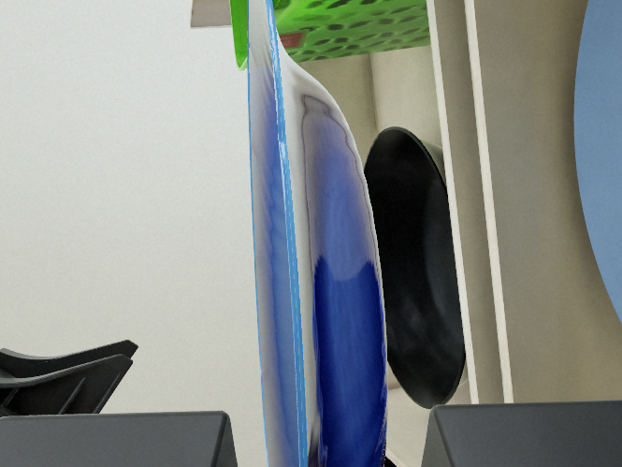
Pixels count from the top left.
In camera coordinates, the blue plate at (x=308, y=210) has a depth of six inches.
From the lens, point (x=437, y=358) is about twenty inches away.
The estimated depth of point (x=499, y=43) from the camera is eleven inches.
Point (x=572, y=261) lies at roughly twelve inches from the camera.
From the viewpoint of this photo, point (x=490, y=359) is thirteen inches away.
In this image, the depth of point (x=599, y=148) is roughly eleven inches.
